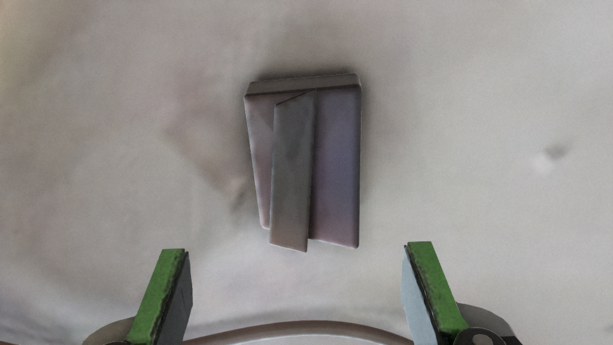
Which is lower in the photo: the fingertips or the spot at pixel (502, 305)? the spot at pixel (502, 305)
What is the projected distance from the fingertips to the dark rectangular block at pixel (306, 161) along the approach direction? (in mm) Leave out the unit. 50
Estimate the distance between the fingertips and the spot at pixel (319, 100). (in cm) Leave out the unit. 6.7
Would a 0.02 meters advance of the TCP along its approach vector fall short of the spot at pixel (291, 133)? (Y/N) Y
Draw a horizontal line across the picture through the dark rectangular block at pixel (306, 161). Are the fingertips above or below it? below
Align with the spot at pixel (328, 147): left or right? right
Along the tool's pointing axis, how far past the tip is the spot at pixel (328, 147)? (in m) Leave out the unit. 0.053
